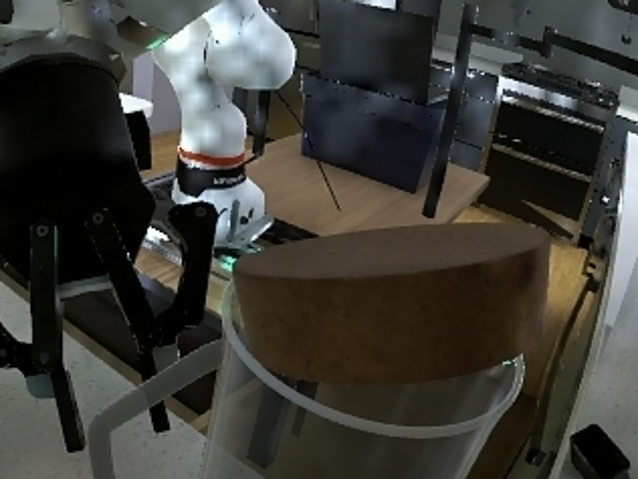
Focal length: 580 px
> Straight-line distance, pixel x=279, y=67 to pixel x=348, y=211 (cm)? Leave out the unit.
54.5
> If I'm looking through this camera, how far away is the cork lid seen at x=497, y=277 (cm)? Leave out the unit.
15.3
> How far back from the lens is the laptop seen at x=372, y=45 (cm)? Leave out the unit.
145.5
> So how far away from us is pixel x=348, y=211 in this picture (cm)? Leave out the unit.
136.4
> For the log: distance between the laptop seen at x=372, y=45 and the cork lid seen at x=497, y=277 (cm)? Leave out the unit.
140.0
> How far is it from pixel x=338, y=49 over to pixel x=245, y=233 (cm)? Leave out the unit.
69.7
